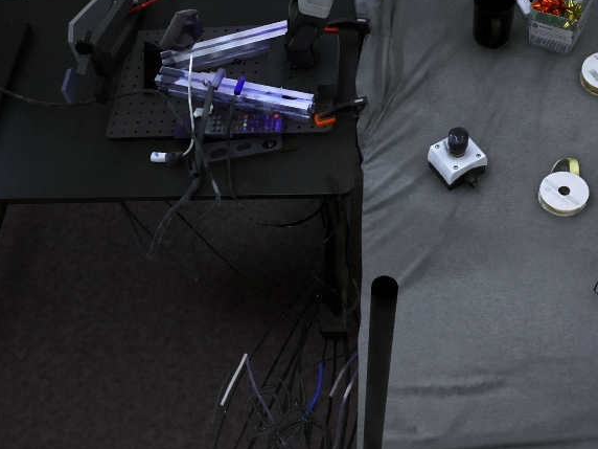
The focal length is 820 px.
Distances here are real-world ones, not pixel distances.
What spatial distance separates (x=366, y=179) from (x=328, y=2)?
329 millimetres

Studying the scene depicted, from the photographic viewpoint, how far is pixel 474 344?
1322mm

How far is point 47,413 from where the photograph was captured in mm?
2133

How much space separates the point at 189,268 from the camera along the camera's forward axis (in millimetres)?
2329

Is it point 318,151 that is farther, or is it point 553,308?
point 318,151

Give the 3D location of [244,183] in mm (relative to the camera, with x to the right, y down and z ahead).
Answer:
(-104, -77, 1558)

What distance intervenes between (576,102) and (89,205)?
4.922 feet

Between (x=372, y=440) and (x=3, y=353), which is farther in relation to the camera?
(x=3, y=353)

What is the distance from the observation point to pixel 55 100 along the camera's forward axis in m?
1.74

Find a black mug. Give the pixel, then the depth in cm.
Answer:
[488, 29], 162.2 cm

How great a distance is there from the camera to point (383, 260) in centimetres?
143.1

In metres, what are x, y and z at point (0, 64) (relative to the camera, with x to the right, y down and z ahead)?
(-0.652, -0.349, 1.794)

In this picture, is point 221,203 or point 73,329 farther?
point 221,203

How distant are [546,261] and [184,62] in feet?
2.69

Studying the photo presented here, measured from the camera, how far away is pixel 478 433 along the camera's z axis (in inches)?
48.91

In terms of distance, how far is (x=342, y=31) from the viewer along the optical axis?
5.750 ft

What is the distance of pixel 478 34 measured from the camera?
1.65 meters

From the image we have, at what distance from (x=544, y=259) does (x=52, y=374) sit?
138.1 centimetres
